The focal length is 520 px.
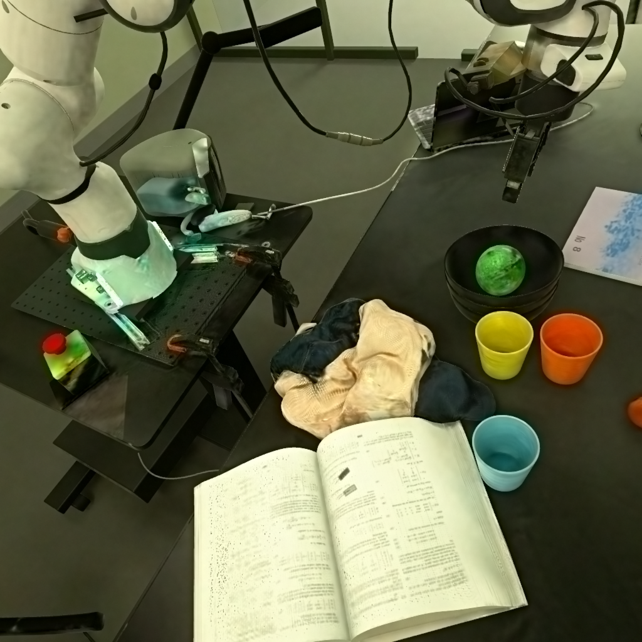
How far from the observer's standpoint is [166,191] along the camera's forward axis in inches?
39.24

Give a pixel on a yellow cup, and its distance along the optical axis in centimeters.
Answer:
(505, 345), 80.1 centimeters

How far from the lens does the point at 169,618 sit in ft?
2.183

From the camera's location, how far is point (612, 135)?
42.94 inches

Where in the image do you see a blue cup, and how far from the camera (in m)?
(506, 446), 0.696 m

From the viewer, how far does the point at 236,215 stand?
1.066 meters

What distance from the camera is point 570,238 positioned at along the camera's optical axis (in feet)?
3.012

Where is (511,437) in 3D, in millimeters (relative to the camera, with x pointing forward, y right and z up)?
(678, 247, -151)

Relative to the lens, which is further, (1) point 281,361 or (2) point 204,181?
(2) point 204,181

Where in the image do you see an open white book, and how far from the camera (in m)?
(395,488), 0.656 m

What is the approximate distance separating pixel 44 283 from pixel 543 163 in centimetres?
107.5

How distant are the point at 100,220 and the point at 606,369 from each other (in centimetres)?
80.3

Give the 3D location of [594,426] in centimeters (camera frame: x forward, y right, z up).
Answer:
(70.9, 37.0, -14.3)

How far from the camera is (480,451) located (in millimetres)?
684

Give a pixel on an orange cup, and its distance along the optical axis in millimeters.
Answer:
(568,351), 776 millimeters

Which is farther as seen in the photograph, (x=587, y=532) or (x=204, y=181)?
(x=204, y=181)

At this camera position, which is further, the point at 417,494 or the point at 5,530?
the point at 5,530

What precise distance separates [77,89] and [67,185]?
0.134 metres

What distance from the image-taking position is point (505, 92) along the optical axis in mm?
1045

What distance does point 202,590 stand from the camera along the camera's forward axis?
0.665 metres

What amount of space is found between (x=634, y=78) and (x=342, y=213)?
1.250 meters

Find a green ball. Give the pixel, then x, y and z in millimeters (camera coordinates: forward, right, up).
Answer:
[503, 278], at (782, 272, 64)

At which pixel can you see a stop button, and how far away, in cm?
[74, 374], 87.9 cm
